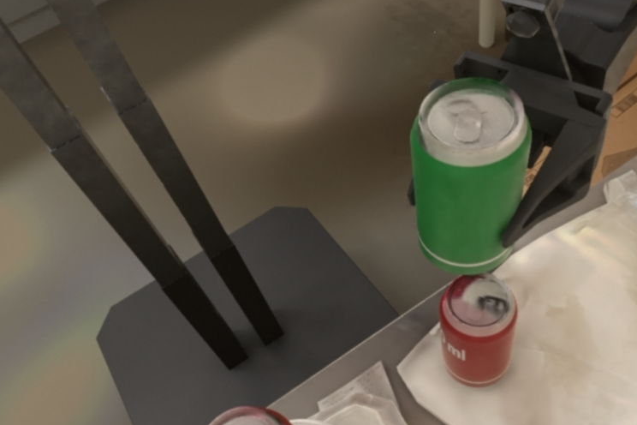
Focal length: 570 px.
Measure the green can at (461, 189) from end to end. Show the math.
Actual span ≈ 12.4 cm
Edge pixels: (448, 272), (480, 78)
Apparent span = √((480 − 448)² + (272 − 78)²) = 197 px
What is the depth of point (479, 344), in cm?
46.8
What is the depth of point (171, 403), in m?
1.230
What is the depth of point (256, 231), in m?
1.461
